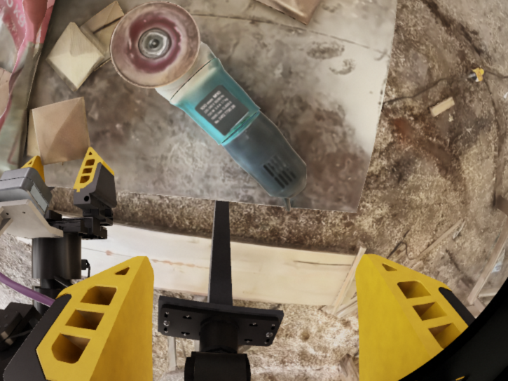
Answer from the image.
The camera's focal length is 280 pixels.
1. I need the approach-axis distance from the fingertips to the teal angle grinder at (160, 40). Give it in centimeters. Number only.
19.7
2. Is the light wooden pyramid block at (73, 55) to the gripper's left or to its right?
left
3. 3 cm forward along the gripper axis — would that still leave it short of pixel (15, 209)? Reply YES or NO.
YES
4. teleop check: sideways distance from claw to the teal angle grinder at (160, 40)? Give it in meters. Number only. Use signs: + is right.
-0.078
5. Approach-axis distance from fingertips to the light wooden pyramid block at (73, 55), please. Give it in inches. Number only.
10.4
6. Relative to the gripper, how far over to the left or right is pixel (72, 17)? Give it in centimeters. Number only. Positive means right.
-22.5
